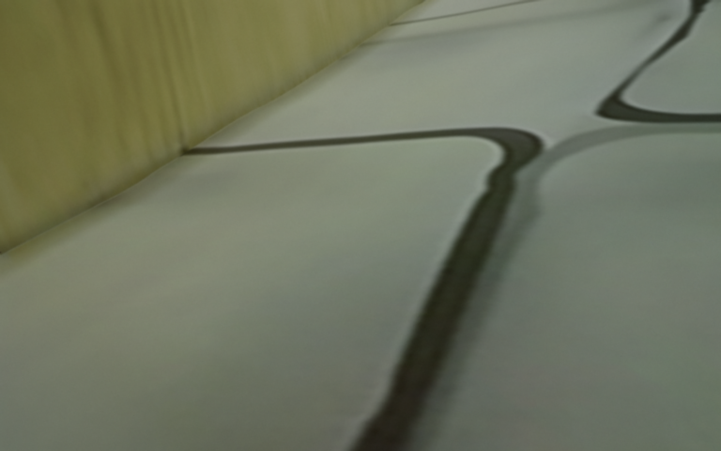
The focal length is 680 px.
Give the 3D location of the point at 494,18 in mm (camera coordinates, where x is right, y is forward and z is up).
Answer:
(71, 363, 110)

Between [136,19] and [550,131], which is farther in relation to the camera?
[136,19]

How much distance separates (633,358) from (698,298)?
20mm

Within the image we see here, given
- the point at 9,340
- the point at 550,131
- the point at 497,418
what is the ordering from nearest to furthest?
the point at 497,418 → the point at 9,340 → the point at 550,131

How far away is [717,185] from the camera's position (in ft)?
0.496

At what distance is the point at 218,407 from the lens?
11.4 cm

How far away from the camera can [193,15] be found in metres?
0.264

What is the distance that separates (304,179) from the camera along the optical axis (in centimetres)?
20.9

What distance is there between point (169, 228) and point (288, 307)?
0.224 ft

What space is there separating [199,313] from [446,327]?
0.176 ft

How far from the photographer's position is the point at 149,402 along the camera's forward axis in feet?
0.389

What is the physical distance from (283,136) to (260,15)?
0.079 meters

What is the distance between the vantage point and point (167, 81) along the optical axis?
254 millimetres

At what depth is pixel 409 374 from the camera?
113 millimetres

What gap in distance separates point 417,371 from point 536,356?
2.0cm

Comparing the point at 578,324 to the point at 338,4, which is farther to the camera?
the point at 338,4

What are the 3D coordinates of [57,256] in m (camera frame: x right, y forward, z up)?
(-0.084, 0.188, -0.008)

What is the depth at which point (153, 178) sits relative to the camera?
0.243 m

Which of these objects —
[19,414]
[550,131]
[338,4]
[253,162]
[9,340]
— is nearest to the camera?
[19,414]

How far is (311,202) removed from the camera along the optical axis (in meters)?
0.191

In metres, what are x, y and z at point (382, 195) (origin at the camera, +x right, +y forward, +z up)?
(0.006, 0.185, 0.008)

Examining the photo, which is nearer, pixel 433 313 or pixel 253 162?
pixel 433 313

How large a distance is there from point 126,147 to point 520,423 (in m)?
0.183
